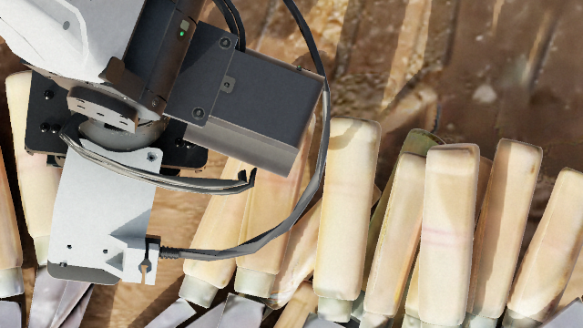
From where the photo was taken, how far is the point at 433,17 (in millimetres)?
1224

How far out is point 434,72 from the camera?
122.2cm

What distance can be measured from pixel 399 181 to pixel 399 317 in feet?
0.27

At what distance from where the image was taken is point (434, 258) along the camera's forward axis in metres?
1.11

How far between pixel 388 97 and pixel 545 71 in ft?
0.33

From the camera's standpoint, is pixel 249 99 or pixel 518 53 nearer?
pixel 249 99

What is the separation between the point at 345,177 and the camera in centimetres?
113.9

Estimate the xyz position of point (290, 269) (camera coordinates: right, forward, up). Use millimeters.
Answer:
(-1, 1169, -62)

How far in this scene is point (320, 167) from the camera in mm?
1092

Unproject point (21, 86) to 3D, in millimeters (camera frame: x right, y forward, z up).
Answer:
(-160, 1170, 46)

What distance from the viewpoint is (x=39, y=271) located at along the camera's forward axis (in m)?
1.18

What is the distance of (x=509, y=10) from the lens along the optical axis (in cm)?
122.7

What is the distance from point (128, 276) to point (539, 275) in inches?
9.64

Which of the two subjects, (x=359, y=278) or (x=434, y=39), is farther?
(x=434, y=39)

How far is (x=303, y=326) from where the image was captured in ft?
3.77

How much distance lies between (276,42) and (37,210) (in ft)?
0.60

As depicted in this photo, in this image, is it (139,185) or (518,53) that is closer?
(139,185)
